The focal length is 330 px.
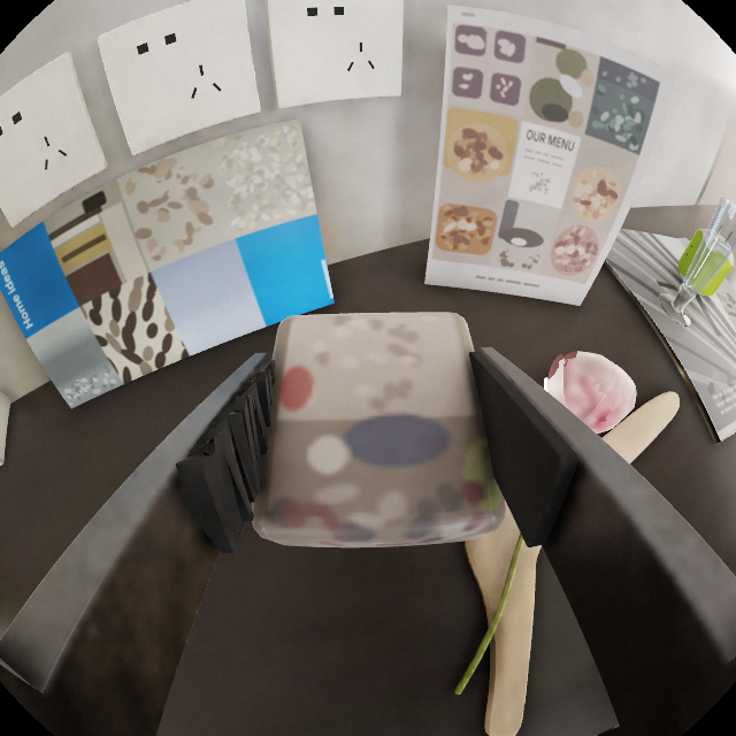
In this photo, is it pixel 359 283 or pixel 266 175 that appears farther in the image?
pixel 359 283

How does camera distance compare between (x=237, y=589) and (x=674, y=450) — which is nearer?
(x=237, y=589)

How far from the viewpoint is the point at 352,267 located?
0.896 ft

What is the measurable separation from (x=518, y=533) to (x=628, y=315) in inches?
9.23

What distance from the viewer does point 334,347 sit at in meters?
0.083

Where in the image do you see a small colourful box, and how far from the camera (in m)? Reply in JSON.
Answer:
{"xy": [392, 409], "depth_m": 0.073}

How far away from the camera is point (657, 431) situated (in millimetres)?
170

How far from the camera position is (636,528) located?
0.025m

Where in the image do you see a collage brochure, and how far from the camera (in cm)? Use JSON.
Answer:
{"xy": [120, 312], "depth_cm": 18.4}

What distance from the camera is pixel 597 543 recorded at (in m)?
0.031

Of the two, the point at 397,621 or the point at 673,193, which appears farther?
the point at 673,193

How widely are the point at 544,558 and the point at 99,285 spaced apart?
12.55 inches

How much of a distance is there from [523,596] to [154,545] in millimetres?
168

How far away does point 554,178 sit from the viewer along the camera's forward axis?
0.557ft

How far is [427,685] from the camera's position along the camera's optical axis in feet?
0.352

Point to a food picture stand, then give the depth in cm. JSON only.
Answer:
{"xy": [559, 212], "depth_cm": 18.7}

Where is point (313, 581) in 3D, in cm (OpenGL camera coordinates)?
(-2.7, -10.7, -14.2)

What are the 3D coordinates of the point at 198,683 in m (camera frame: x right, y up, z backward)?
(-0.089, -0.166, -0.102)

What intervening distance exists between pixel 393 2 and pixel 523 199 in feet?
0.524

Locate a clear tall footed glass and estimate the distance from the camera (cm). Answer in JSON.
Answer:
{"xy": [713, 243], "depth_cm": 16.5}

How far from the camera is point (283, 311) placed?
235 millimetres
